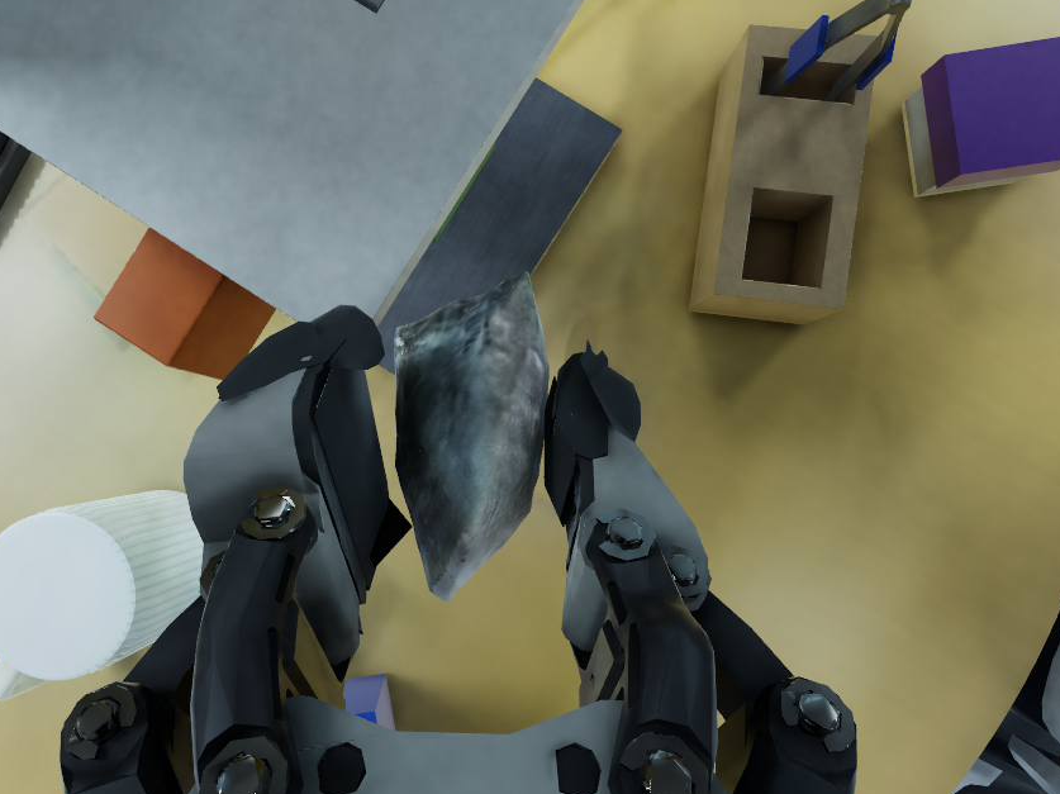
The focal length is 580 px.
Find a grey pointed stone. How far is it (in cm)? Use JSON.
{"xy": [465, 498], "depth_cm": 10.5}
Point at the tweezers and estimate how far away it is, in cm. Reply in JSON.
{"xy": [828, 36], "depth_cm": 27.3}
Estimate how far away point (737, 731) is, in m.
0.08
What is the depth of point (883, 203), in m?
0.35
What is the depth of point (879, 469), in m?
0.35
